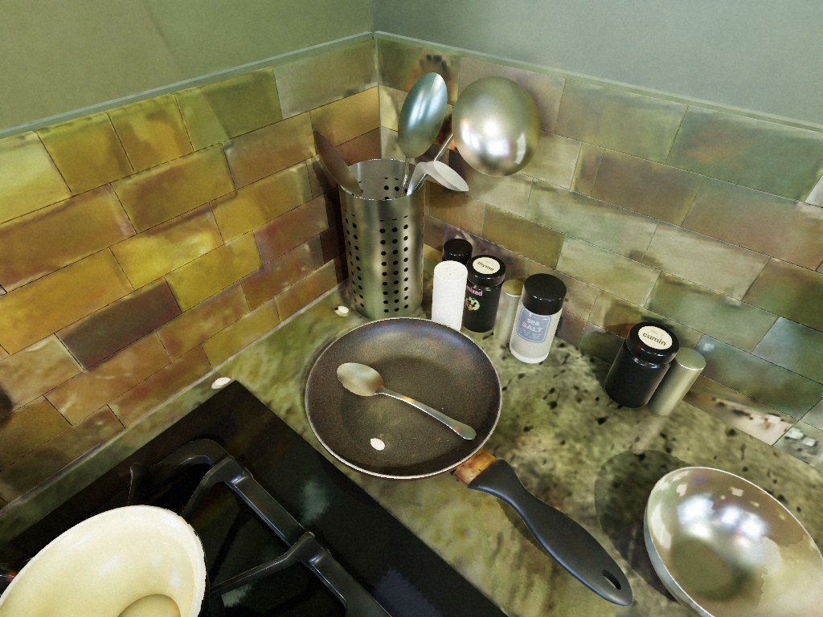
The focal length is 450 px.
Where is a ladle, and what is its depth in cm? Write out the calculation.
Position in the image: (493, 125)
Edge pixels: (478, 171), (514, 81)
Size in pixels = √((514 − 478)² + (171 − 81)²) = 97 px
True size ≈ 8.4 cm
Distance from the camera = focal length × true size / size in pixels = 450 × 8.4 / 97 = 39.0 cm
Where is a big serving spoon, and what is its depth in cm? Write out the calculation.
Position in the image: (424, 125)
Edge pixels: (397, 128), (433, 140)
Size in pixels = √((433 − 397)² + (140 − 128)²) = 38 px
True size ≈ 4.3 cm
Distance from the camera = focal length × true size / size in pixels = 450 × 4.3 / 38 = 50.9 cm
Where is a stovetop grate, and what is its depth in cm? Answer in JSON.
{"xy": [260, 500], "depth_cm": 38.7}
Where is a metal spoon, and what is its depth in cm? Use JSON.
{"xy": [366, 382], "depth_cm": 51.0}
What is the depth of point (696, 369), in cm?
43.4
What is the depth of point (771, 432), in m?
0.456
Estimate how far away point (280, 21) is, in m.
0.426
